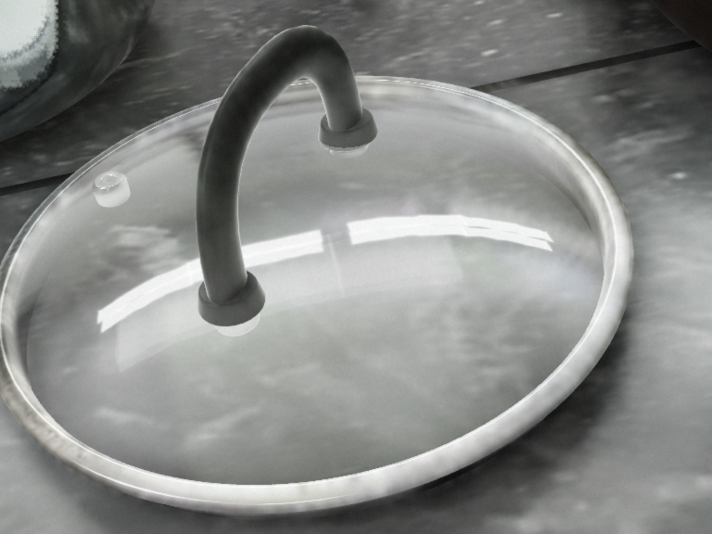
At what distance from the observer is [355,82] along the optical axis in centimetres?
33.5

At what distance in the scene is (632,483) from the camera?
0.907 ft

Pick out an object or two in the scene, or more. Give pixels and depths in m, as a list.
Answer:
- small glass pot lid (335, 294): 0.297 m

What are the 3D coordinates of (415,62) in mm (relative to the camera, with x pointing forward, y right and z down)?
(420, 20, -68)

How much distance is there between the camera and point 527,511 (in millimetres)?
275

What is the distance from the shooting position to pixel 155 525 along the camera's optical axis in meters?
0.28

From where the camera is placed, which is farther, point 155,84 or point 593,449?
point 155,84

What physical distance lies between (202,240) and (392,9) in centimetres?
19.2

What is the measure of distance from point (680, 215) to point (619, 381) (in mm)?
65

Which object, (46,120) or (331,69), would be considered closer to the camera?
(331,69)

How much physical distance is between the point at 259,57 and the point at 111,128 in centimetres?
13.6

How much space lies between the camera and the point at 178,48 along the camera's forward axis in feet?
1.47

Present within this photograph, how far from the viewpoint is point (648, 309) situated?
1.040 ft

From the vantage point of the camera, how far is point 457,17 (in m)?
0.44

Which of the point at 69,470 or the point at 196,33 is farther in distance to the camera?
the point at 196,33

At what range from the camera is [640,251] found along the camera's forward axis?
13.14 inches

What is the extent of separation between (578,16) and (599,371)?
168mm

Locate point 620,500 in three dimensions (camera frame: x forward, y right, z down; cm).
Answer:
(27.4, 5.7, 5.1)
